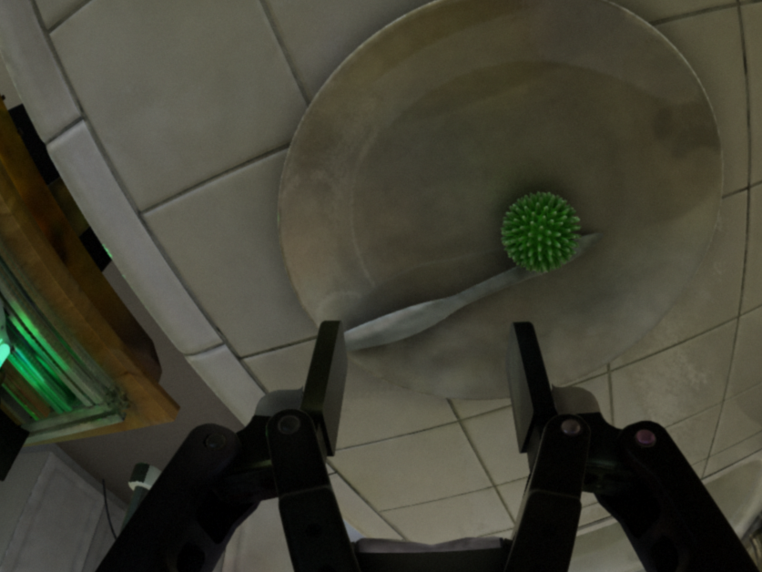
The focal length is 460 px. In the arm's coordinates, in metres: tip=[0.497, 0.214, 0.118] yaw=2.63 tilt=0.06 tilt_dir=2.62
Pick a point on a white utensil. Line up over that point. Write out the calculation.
White utensil: at (422, 314)
Spot straight below the gripper: (414, 216)
Gap right in the image ≈ 0.003 m
Gap up in the image ≈ -0.044 m
Image right, in the arm's axes = (cos(yaw), sin(yaw)) = (cos(2.63), sin(2.63)) = (-0.872, 0.490)
Image up, in the arm's axes = (-sin(yaw), cos(yaw)) = (-0.490, -0.872)
Move = gap right · image right + gap up · image up = 0.003 · (-0.872, 0.490) + (-0.044) · (-0.490, -0.872) = (0.019, 0.040) m
Goal = tip + move = (0.497, 0.214) + (0.019, 0.040) = (0.516, 0.254) m
Length of the move = √(0.019² + 0.040²) = 0.044 m
Already lined up (within 0.02 m)? 0.044 ≥ 0.02, so no
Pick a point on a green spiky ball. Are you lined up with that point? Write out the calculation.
Green spiky ball: at (548, 225)
Spot straight below the gripper: (414, 216)
Gap right in the image ≈ 0.056 m
Gap up in the image ≈ 0.009 m
Image right, in the arm's axes = (cos(yaw), sin(yaw)) = (cos(2.63), sin(2.63)) = (-0.872, 0.490)
Image up, in the arm's axes = (-sin(yaw), cos(yaw)) = (-0.490, -0.872)
Move = gap right · image right + gap up · image up = 0.056 · (-0.872, 0.490) + 0.009 · (-0.490, -0.872) = (-0.053, 0.020) m
Goal = tip + move = (0.497, 0.214) + (-0.053, 0.020) = (0.444, 0.234) m
Length of the move = √((-0.053)² + 0.020²) = 0.057 m
Lined up (within 0.02 m)? 0.057 ≥ 0.02, so no
